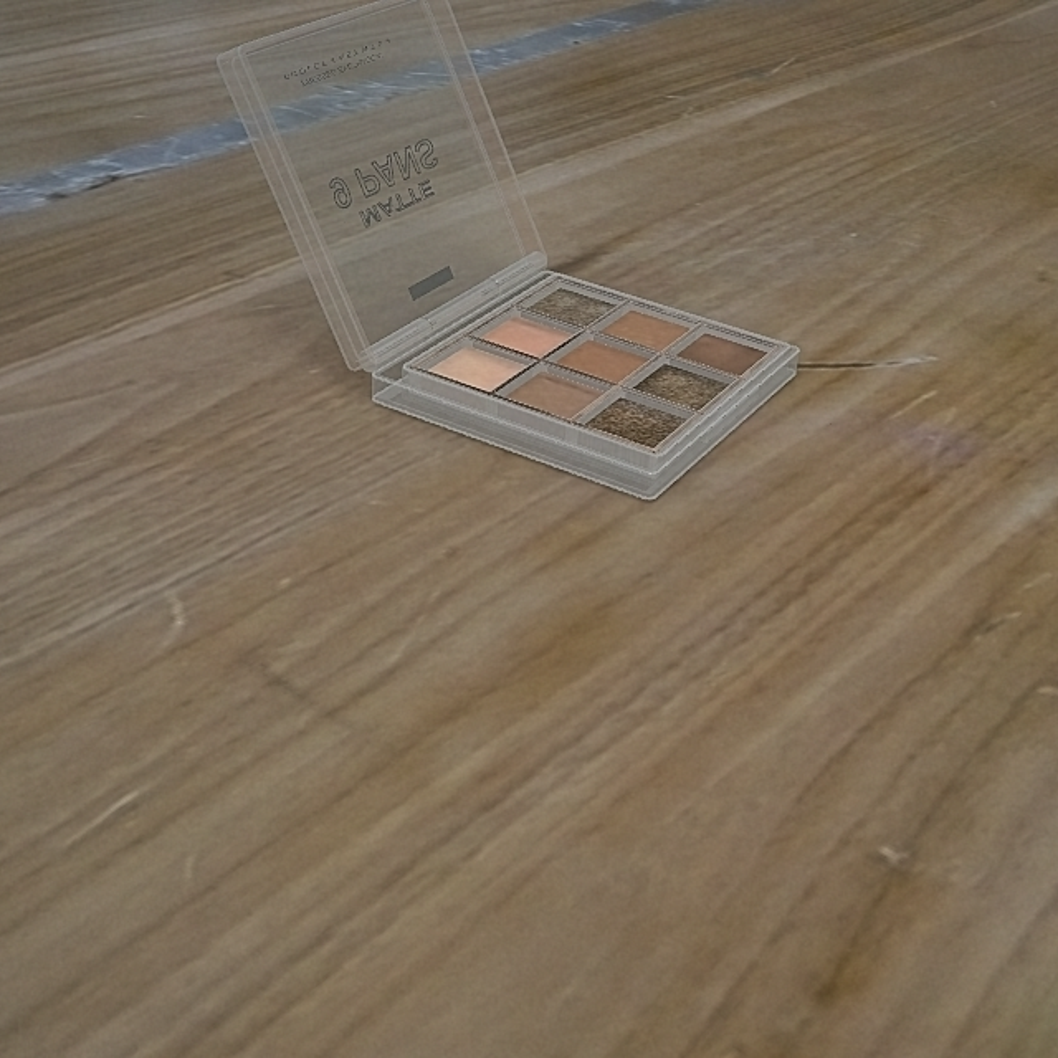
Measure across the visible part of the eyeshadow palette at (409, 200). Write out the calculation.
True span ≈ 12.2 cm
Edges: (244, 37), (689, 475)
Apparent span = √((689 − 244)² + (475 − 37)²) = 624 px
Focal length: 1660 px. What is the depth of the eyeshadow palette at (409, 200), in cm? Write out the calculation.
Distance from the camera = focal length × true span ÷ apparent span = 1660 × 12.2 ÷ 624 = 32.5 cm
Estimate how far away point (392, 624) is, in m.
0.28
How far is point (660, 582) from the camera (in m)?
0.29
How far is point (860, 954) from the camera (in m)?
0.22
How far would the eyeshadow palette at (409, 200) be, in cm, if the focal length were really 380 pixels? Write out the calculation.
Distance from the camera = focal length × true span ÷ apparent span = 380 × 12.2 ÷ 624 = 7.4 cm
